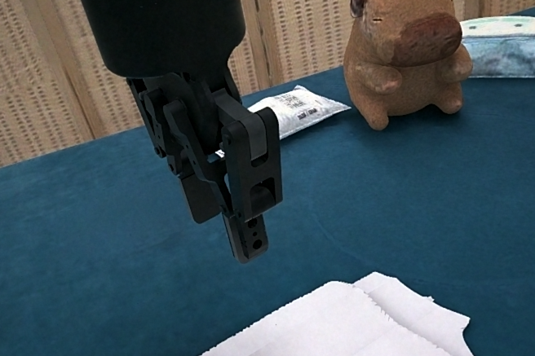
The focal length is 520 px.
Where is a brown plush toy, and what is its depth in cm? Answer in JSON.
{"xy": [422, 46], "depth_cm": 55.0}
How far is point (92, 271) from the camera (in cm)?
54.3
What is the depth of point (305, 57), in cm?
134.4
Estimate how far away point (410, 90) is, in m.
0.63
